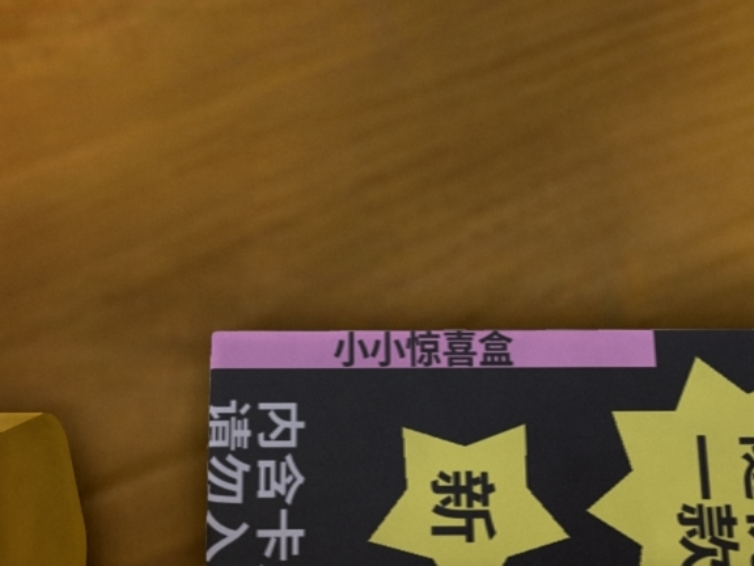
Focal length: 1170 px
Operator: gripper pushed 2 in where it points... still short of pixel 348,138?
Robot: no
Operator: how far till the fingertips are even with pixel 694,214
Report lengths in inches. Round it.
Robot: 1 in
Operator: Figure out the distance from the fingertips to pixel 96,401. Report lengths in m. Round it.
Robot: 0.04 m
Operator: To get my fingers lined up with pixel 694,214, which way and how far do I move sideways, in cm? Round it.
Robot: right by 1 cm
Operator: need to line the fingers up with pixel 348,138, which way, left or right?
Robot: left
